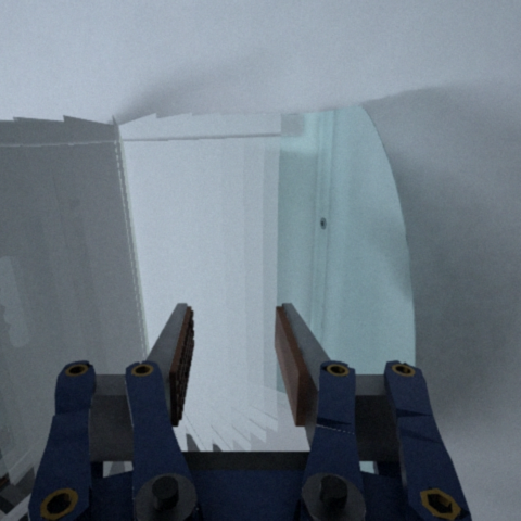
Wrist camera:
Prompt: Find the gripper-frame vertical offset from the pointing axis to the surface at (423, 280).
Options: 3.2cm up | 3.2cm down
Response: 3.2cm down

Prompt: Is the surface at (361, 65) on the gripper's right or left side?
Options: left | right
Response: right

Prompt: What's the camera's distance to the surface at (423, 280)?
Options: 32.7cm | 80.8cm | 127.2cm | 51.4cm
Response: 32.7cm

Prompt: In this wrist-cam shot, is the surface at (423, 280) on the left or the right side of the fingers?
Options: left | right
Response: right

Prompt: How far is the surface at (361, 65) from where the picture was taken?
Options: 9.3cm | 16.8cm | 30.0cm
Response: 30.0cm

